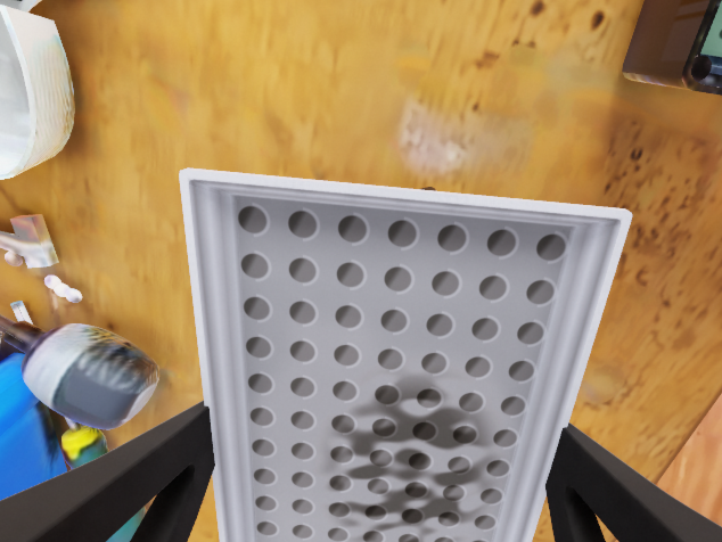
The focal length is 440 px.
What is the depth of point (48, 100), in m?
0.147
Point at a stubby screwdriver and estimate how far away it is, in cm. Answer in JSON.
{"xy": [97, 396], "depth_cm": 17.9}
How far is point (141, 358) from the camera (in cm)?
19.6
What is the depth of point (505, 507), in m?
0.120
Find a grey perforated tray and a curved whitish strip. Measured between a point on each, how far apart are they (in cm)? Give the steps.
Grey perforated tray: pixel (372, 347), depth ≈ 10.2 cm
Curved whitish strip: pixel (19, 244), depth ≈ 18.6 cm
Difference in the image plane ≈ 15.8 cm
Depth difference = 18.6 - 10.2 = 8.4 cm
Straight-line distance = √(difference in the image plane² + depth difference²) = √(15.8² + 8.4²) = 17.9 cm
